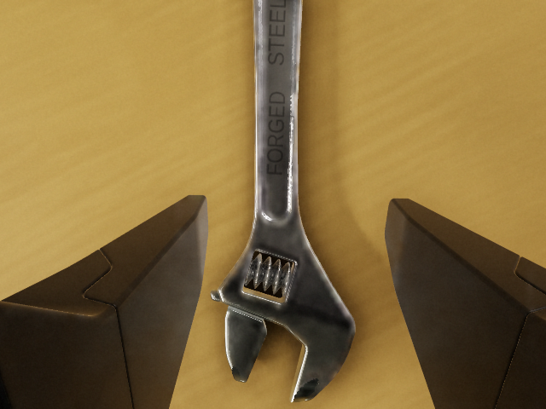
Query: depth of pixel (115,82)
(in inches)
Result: 5.9 in
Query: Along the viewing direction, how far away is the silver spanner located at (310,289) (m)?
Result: 0.139 m
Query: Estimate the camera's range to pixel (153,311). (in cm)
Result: 7.3 cm
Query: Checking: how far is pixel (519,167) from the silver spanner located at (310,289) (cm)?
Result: 7.8 cm
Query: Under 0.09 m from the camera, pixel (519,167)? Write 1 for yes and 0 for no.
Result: 0
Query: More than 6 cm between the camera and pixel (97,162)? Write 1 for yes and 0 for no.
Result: 1
